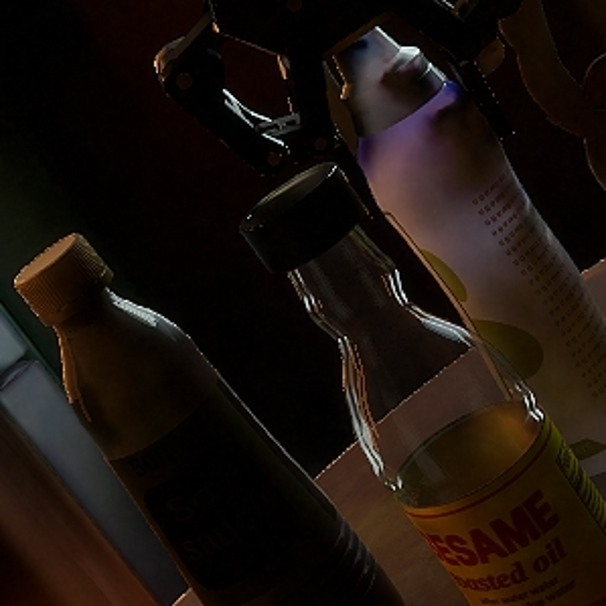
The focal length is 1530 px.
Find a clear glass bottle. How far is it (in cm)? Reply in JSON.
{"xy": [465, 406], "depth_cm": 45.8}
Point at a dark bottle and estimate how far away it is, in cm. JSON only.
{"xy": [246, 509], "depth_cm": 58.9}
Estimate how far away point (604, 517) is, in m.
0.485
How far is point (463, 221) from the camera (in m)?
0.592
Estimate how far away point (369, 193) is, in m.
0.604
